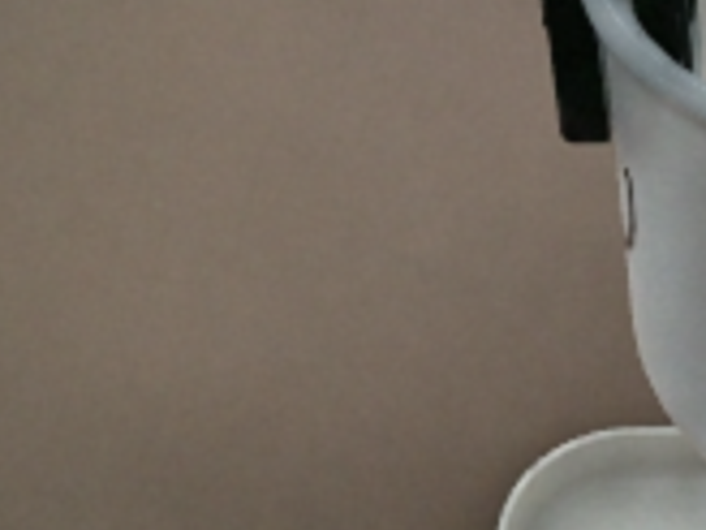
Report the depth value at the spot at <393, 226>. Use a full sentence.
=> The photo places the spot at <393, 226> at a depth of 60.8 cm.
How much further from the camera does the spot at <40, 527> appear to be than the spot at <703, 290>? Use a full sentence.
=> The difference in camera distance, the spot at <40, 527> minus the spot at <703, 290>, is 26.2 cm.
Work out how far the spot at <62, 480> is from the camera's viewpoint. Use a full sentence.
=> From the lens, the spot at <62, 480> is about 55.8 cm away.
Depth reading at the spot at <591, 437>? Use a full sentence.
=> The spot at <591, 437> has a depth from the camera of 52.2 cm.
The spot at <337, 325> is less than 20 cm from camera, true?
=> Nope.
The spot at <62, 480> and the spot at <40, 527>: distance? Use a full sentence.
=> The actual distance between the spot at <62, 480> and the spot at <40, 527> is close to 1.5 cm.
So is the spot at <406, 96> further from the camera than 110 cm, would you say?
=> Nope.
